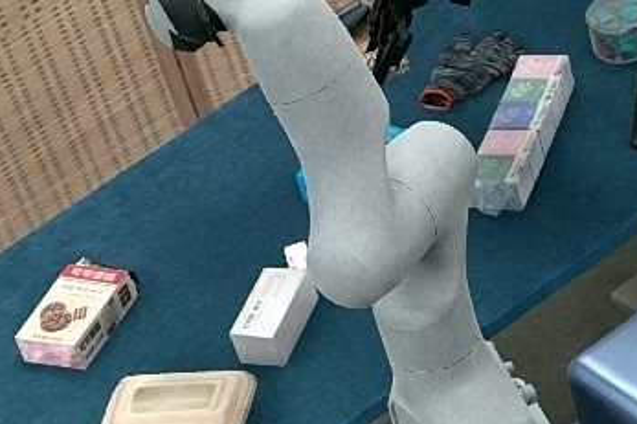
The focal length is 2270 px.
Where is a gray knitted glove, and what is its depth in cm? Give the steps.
Location: (494, 57)
Endpoints: (427, 86), (513, 36)
Span in the image = sqrt((513 - 427)**2 + (86 - 36)**2) = 99 px
True span ~ 14.5 cm
Distance from the camera = focal length * true span / span in the image = 2270 * 14.5 / 99 = 332.5 cm
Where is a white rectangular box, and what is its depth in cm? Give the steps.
Location: (281, 325)
Endpoints: (250, 363), (297, 269)
Span in the image = sqrt((297 - 250)**2 + (363 - 269)**2) = 105 px
True span ~ 14.1 cm
Distance from the camera = focal length * true span / span in the image = 2270 * 14.1 / 105 = 304.8 cm
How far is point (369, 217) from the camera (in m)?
2.439
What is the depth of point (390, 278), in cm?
245.9
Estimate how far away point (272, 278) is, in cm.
300.0
